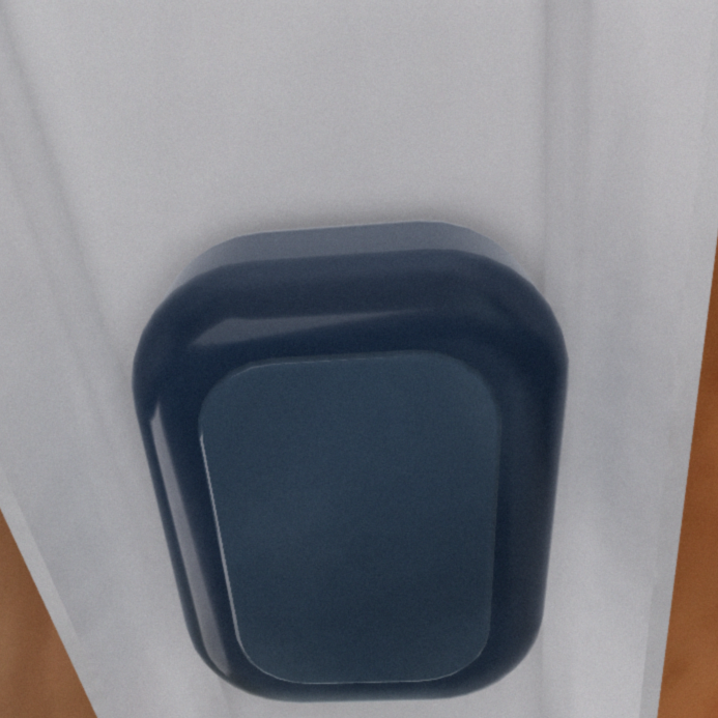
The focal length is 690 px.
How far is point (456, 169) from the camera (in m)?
0.082
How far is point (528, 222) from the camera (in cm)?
8.5
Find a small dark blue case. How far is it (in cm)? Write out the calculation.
Position in the image: (276, 383)
Endpoints: (148, 466), (560, 457)
Apparent size = √((560 - 148)² + (466 - 457)²) = 412 px
Physical size ≈ 4.5 cm
Distance = focal length × physical size / apparent size = 690 × 4.5 / 412 = 7.5 cm
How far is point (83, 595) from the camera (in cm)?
9.3
